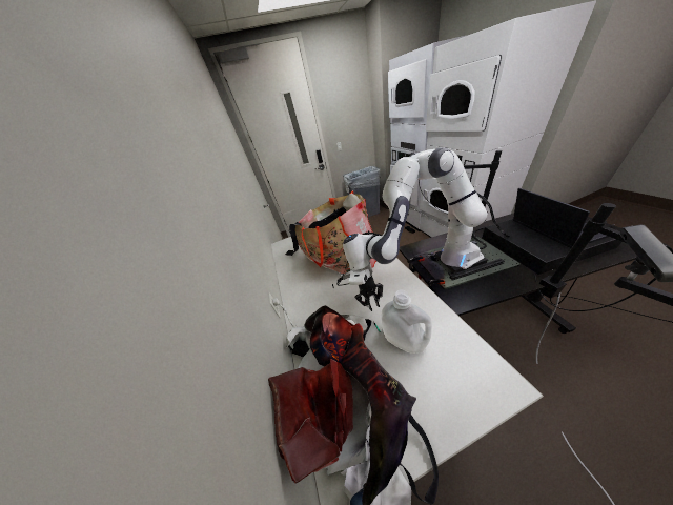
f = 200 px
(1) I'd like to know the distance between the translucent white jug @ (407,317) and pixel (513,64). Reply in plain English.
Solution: They're about 1.905 m apart.
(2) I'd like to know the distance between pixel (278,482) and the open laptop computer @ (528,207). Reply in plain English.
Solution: They're about 1.590 m apart.
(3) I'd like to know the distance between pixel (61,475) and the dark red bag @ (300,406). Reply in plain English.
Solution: They're about 0.469 m apart.
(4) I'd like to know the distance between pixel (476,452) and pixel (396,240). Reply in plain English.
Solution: They're about 1.457 m apart.
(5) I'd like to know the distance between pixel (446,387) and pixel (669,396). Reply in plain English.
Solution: They're about 1.758 m apart.
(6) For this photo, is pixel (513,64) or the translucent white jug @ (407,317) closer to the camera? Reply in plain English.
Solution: The translucent white jug @ (407,317), I think.
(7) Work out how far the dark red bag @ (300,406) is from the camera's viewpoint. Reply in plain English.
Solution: It's 0.522 m away.
